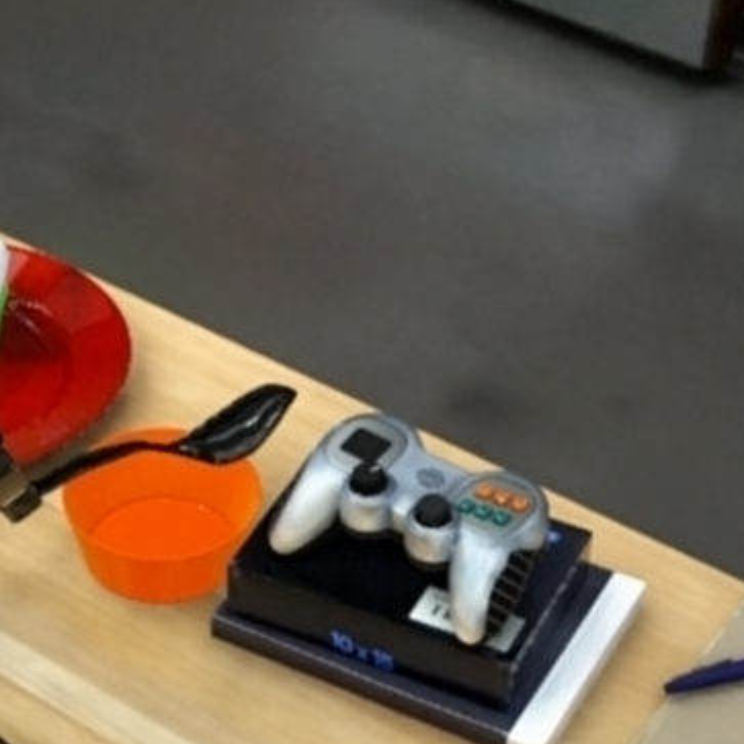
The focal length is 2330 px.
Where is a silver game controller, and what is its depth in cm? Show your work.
Position in the image: (439, 523)
Edge pixels: (301, 465), (528, 575)
Size in pixels = sqrt((528 - 301)**2 + (575 - 465)**2) = 252 px
Actual size ~ 14.4 cm
Distance = focal length * actual size / size in pixels = 2330 * 14.4 / 252 = 133.1 cm
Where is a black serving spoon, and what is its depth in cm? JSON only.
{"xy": [251, 415], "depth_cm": 138.2}
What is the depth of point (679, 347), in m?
3.164
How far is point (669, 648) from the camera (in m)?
1.348
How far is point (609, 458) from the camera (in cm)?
297.4
